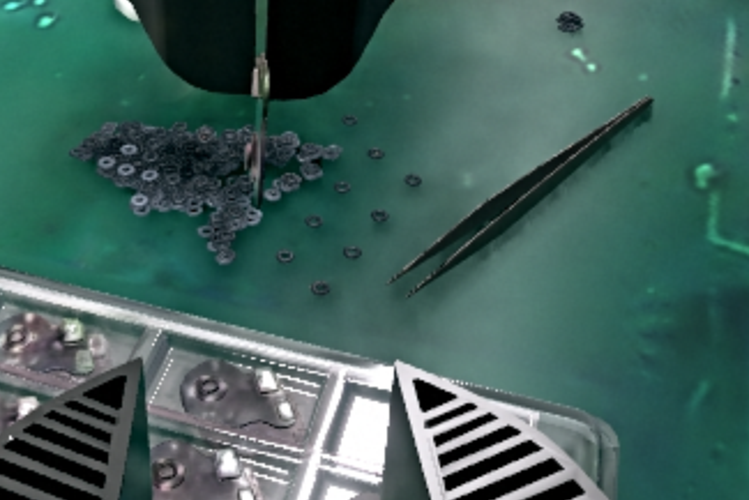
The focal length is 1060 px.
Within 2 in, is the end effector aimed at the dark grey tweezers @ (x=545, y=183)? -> no
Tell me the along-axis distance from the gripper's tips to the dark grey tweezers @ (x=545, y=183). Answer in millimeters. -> 181 mm
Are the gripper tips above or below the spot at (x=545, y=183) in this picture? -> below
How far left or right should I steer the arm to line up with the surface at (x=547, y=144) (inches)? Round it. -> right: 4 in
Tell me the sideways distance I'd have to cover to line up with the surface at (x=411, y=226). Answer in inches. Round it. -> right: 2 in
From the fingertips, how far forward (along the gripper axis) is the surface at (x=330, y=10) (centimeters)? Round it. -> 6 cm
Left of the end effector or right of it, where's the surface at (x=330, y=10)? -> right
